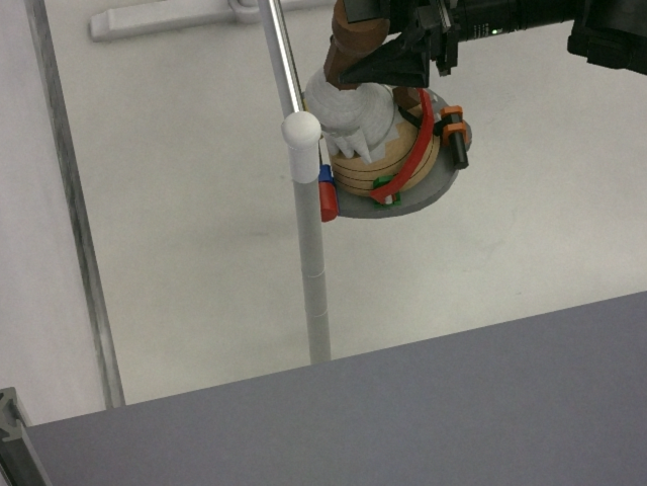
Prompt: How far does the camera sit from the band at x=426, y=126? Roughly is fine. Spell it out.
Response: six feet

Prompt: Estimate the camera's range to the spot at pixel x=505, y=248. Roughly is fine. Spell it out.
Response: seven feet

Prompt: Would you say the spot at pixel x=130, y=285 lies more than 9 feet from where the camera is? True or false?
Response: false

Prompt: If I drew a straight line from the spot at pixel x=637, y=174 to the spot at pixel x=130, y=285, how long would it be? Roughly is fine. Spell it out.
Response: two feet

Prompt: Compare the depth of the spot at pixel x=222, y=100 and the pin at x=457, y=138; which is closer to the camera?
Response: the pin at x=457, y=138

